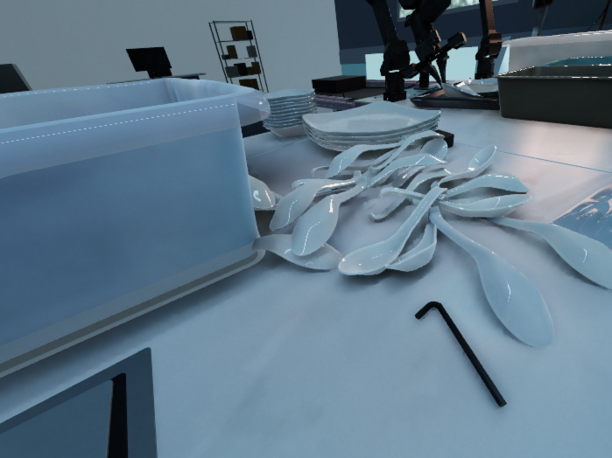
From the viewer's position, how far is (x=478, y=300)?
19.0cm

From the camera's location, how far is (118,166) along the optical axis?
0.204 metres

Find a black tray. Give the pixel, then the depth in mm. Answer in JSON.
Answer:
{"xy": [433, 98], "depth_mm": 748}

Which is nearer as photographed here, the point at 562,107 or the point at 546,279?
the point at 546,279

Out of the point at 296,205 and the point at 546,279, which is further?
the point at 296,205

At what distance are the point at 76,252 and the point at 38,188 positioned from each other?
46 millimetres

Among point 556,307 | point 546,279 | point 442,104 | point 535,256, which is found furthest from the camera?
point 442,104

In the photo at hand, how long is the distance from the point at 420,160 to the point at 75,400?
1.199 ft

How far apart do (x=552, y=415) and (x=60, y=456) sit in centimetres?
25.7

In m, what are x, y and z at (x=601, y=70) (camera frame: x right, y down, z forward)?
(0.682, -0.369, 0.521)

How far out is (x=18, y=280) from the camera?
0.213m

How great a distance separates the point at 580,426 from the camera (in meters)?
0.112

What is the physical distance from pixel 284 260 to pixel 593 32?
1.504 m

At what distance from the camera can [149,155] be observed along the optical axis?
208 mm

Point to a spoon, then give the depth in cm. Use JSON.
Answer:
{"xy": [425, 245], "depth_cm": 25.5}

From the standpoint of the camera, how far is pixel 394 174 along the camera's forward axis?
16.52 inches

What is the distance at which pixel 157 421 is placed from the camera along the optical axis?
17.9cm

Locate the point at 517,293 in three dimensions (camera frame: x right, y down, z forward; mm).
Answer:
(143, 43, 160)

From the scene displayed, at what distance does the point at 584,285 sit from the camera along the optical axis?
0.576 ft

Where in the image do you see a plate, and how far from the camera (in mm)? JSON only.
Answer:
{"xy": [374, 114], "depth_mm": 654}
